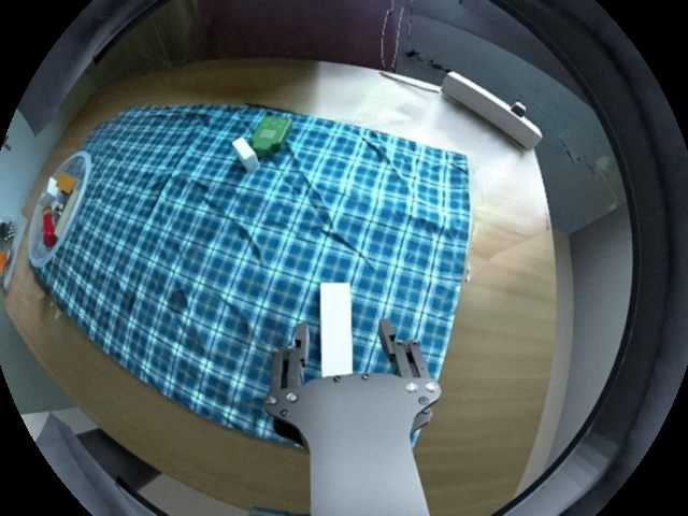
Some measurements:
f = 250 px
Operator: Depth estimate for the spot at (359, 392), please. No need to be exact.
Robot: I'd estimate 11 centimeters.
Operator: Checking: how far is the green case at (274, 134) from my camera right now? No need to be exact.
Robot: The green case at (274, 134) sits about 27 centimeters away.
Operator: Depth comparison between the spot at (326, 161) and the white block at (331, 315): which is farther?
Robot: The spot at (326, 161) is more distant.
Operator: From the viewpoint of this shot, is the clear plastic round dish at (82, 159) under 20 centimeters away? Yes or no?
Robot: No.
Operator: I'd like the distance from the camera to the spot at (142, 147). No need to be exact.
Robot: It's roughly 28 centimeters from the lens.
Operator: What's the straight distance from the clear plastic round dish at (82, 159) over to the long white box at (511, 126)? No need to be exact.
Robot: My estimate is 78 centimeters.
